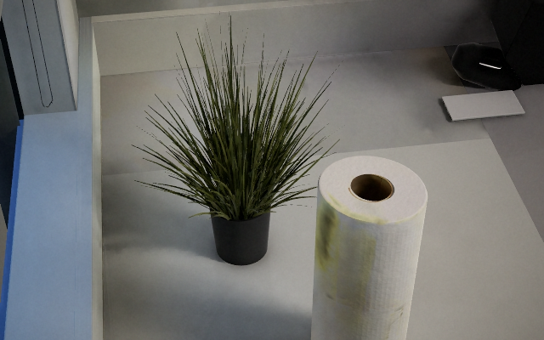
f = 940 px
How far back from the lens is the spot at pixel (482, 204) (meters)? Just the number.
=> 1.30
I want to know how far the paper towel roll seen at (354, 276) is from the camera. In meters, please. Just the number.
=> 0.93
Out of the flat white slab seen at (464, 107) and the green plant seen at (246, 179), which is closer in?
=> green plant
